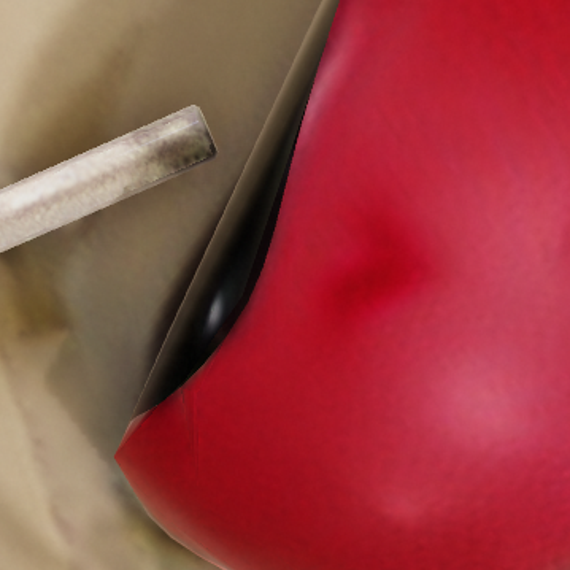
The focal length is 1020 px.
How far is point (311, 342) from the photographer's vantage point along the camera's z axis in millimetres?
95

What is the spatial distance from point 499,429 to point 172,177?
0.049 meters

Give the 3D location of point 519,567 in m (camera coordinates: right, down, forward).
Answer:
(0.025, 0.030, 0.108)

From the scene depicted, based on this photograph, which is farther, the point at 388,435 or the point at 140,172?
the point at 140,172

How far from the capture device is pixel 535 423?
0.100 m

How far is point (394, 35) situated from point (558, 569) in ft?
0.191

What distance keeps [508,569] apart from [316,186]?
0.046 metres

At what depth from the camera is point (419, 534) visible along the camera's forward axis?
105 mm

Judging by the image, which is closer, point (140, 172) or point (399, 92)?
point (399, 92)

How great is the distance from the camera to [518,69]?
94 millimetres

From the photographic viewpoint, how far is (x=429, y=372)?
0.096 m

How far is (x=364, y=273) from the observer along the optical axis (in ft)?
0.308

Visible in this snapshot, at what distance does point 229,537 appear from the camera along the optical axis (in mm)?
110

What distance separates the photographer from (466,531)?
105 mm

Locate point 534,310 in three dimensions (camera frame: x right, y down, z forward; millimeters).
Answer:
(23, 2, 96)

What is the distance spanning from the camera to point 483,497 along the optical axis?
0.336 feet

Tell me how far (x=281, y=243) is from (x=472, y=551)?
39mm

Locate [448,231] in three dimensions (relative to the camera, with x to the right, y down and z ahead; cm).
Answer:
(1.5, -0.5, 9.3)

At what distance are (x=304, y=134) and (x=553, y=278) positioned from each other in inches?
1.05

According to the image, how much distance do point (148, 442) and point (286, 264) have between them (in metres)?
0.027
